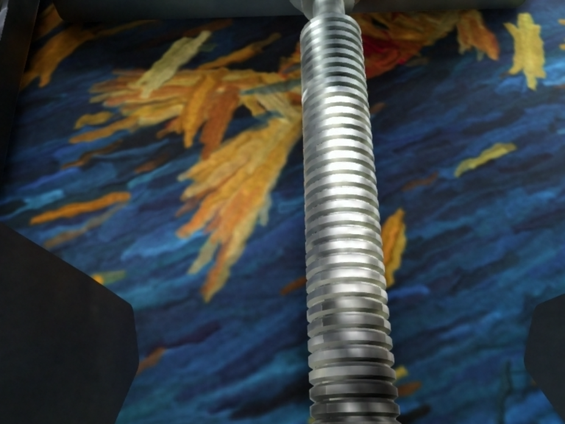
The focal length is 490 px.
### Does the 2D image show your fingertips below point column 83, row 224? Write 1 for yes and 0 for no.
1

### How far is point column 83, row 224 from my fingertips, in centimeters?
about 7.4 centimeters

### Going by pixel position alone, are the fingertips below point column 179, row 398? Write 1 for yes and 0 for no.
0

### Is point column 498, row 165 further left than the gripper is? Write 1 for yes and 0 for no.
0

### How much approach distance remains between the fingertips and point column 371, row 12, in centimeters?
about 10.3 centimeters

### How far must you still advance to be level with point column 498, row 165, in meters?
about 0.062 meters

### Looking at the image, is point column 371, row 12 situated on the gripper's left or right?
right

